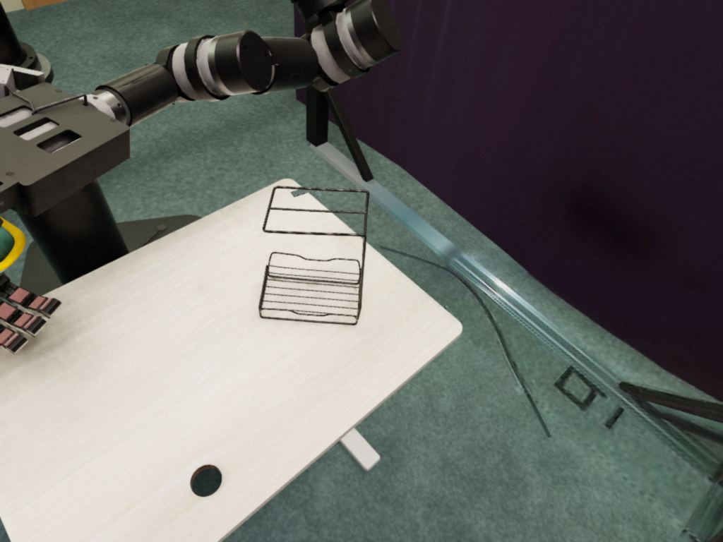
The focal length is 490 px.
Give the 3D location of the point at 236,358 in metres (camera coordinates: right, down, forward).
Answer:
(-0.233, 0.164, 0.911)

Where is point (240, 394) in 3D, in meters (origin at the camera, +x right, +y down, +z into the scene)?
(-0.215, 0.220, 0.866)

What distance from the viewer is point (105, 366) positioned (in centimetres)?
88.0

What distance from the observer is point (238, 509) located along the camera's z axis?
748mm

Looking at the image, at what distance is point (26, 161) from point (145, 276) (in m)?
0.608

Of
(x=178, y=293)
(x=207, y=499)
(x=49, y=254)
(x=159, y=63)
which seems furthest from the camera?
(x=49, y=254)

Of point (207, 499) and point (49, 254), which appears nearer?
point (207, 499)

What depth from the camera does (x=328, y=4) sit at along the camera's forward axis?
75.7 centimetres

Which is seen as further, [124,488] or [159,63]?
[124,488]

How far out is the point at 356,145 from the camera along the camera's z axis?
2321 mm

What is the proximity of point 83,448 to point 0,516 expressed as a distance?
131mm

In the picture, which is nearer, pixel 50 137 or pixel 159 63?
pixel 50 137

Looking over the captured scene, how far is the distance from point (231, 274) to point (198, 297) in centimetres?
8.4

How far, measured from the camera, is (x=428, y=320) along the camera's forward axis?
1.002 metres

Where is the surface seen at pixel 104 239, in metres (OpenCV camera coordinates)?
(-0.582, -0.071, 1.101)

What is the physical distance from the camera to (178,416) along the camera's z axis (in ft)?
2.734

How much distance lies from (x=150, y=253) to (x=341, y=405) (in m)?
0.538

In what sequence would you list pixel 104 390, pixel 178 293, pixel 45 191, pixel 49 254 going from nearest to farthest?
pixel 45 191 → pixel 104 390 → pixel 178 293 → pixel 49 254

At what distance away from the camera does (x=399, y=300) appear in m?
1.028

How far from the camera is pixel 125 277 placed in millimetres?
1009

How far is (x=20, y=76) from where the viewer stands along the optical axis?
1.645 feet

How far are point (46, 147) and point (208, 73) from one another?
203mm

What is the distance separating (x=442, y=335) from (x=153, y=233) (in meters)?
1.036
